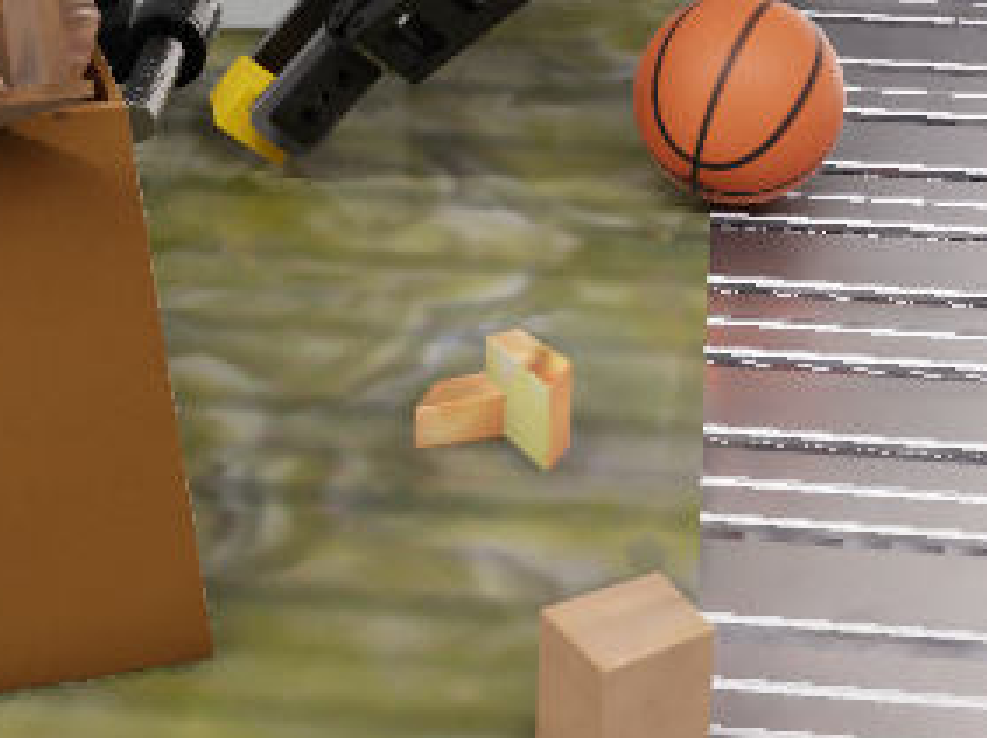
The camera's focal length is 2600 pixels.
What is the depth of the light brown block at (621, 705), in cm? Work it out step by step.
Actual size ≈ 3.4 cm
Edge pixels: (539, 703), (710, 709)
Apparent size = √((710 - 539)² + (709 - 703)²) = 171 px
Depth = focal length · actual size / apparent size = 2600 · 3.4 / 171 = 51.7 cm
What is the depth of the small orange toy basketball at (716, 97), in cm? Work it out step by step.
Actual size ≈ 6.1 cm
Edge pixels: (633, 97), (847, 97)
Apparent size = 847 - 633 = 214 px
Depth = focal length · actual size / apparent size = 2600 · 6.1 / 214 = 74.1 cm
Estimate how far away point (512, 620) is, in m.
0.578
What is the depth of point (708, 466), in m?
0.639
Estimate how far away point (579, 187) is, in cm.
77.9
